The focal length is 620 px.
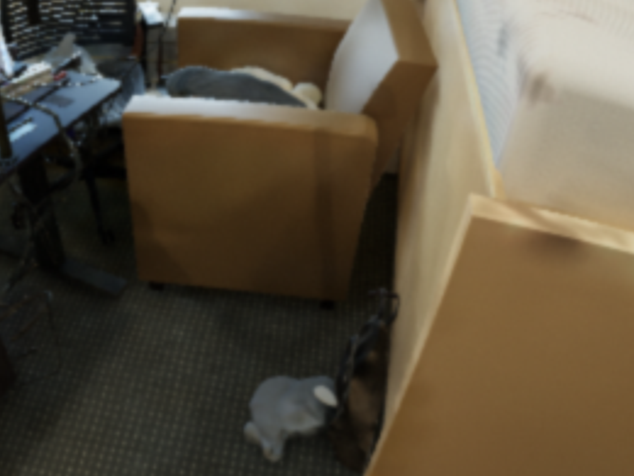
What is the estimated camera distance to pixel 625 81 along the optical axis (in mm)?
694

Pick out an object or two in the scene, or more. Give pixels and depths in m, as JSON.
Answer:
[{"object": "handbag", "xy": [357, 430], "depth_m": 1.444}, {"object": "brown couch", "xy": [286, 167], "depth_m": 1.536}]

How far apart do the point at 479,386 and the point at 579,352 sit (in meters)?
0.168

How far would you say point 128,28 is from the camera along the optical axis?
2011mm

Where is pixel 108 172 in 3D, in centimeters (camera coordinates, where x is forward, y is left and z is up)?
(213.7, 73.6, 24.7)

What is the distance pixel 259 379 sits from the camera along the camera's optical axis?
1665 mm

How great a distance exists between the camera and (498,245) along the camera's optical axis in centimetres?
75.4

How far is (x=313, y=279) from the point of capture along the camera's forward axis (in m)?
1.780

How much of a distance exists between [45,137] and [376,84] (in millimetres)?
788

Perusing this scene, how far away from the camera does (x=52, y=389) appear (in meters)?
1.544

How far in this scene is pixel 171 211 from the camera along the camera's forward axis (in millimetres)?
1633

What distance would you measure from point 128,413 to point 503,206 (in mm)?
1165

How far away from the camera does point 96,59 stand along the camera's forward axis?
85.93 inches

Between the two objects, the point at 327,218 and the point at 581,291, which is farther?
the point at 327,218

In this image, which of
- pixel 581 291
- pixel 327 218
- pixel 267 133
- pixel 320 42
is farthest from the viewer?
pixel 320 42

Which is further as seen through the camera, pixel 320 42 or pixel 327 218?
pixel 320 42

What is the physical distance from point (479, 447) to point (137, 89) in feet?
5.065

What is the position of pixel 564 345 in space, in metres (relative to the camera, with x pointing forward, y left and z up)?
(0.847, -0.360, -0.146)
